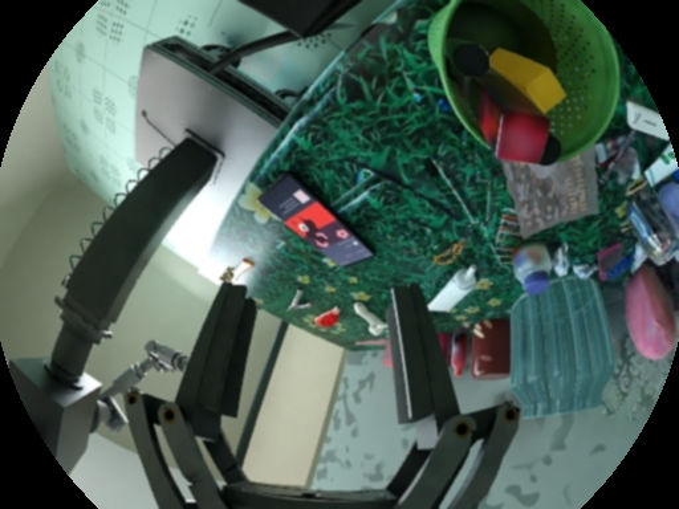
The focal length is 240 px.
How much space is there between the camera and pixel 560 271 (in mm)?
235

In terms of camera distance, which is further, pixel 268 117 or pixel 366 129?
pixel 268 117

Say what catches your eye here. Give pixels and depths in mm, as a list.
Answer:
- red rectangular case [512, 110]: 50 mm
- smartphone [303, 212]: 291 mm
- large clear container [566, 381]: 183 mm

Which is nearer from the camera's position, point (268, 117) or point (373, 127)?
point (373, 127)

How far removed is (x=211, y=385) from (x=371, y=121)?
21.4 cm

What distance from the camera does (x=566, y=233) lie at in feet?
0.671

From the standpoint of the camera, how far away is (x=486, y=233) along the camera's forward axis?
0.827 feet

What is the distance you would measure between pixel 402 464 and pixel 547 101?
0.173 metres

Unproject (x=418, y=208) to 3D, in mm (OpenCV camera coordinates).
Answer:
(87, -50, 254)

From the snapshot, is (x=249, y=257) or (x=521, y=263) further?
(x=249, y=257)

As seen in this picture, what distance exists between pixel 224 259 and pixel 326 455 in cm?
71.9

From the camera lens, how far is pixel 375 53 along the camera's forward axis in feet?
0.448

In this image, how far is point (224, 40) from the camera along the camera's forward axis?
25.02 inches

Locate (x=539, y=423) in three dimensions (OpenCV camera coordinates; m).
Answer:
(0.398, 0.337, 0.276)

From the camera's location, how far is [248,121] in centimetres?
54.4

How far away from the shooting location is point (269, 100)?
22.71 inches

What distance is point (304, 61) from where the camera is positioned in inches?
27.75

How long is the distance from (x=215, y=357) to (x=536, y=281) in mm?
298
